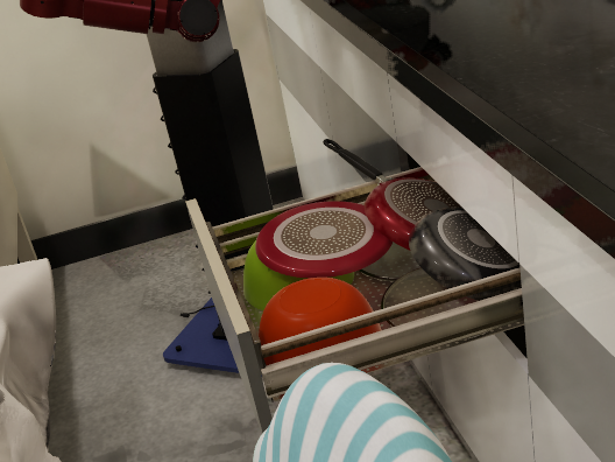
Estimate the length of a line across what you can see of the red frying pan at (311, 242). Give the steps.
Physical size ~ 23.1 cm
Edge pixels: (256, 251), (377, 230)
Size in pixels = sqrt((377 - 256)**2 + (251 - 230)**2) = 123 px
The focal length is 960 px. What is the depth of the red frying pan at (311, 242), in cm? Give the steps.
Depth = focal length * physical size / size in pixels = 960 * 23.1 / 123 = 180.3 cm
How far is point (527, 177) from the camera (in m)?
1.297
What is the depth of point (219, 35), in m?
2.236
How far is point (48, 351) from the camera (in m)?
1.849
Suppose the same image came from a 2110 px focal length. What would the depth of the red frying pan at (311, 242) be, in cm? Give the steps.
Depth = focal length * physical size / size in pixels = 2110 * 23.1 / 123 = 396.3 cm
